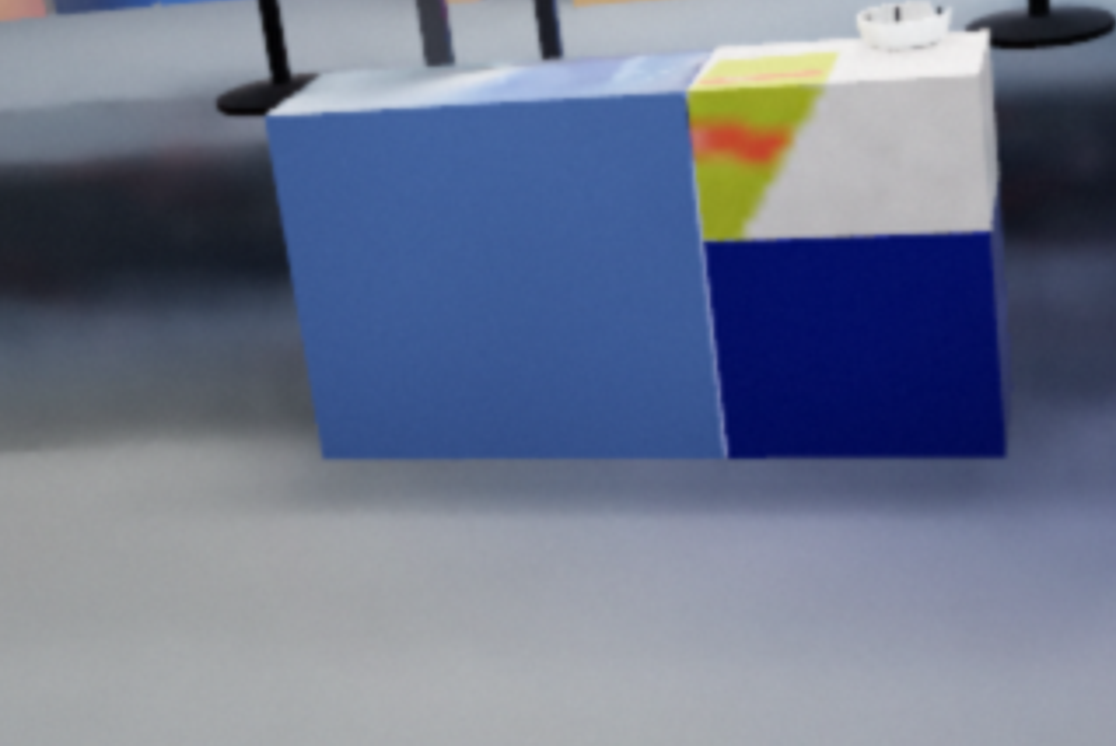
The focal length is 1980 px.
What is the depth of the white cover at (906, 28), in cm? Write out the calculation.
Real span ≈ 11.1 cm
Edges: (860, 28), (948, 28)
Span in pixels = 948 − 860 = 88 px
Depth = focal length × real span / span in pixels = 1980 × 11.1 / 88 = 249.8 cm
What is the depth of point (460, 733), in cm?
207.4
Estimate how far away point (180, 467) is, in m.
2.84
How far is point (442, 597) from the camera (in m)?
2.37
